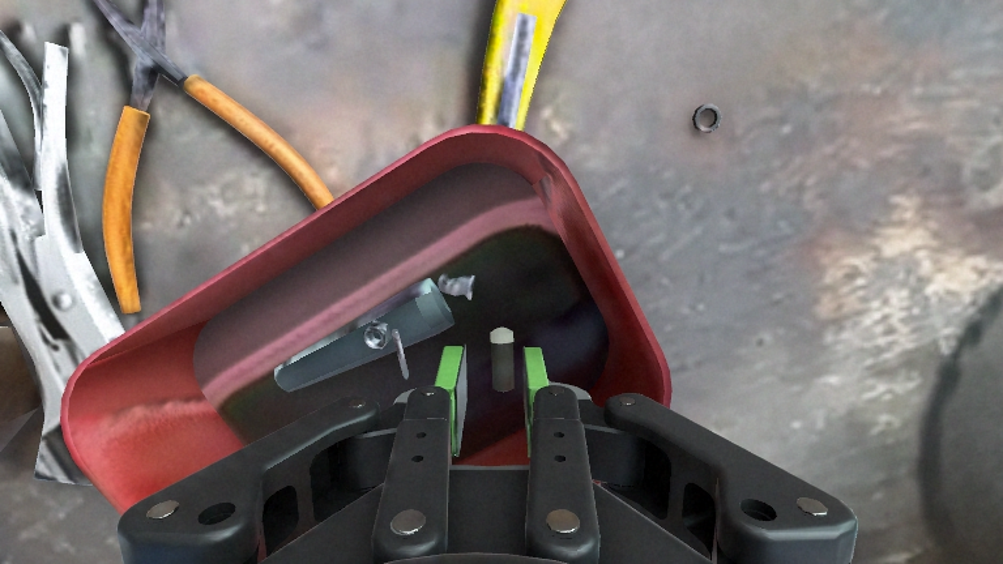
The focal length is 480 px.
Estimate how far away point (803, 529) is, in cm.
8.1
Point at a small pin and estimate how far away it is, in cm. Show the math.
Position in the image: (504, 381)
Opposite edges: (501, 327), (503, 391)
Size in pixels = sqrt((503 - 501)^2 + (391 - 327)^2) = 64 px
Real size ≈ 2.8 cm
Depth = focal length * real size / size in pixels = 480 * 2.8 / 64 = 21.0 cm
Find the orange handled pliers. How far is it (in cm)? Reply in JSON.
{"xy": [114, 212], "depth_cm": 21.0}
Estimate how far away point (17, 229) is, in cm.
20.8
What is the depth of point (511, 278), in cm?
19.9
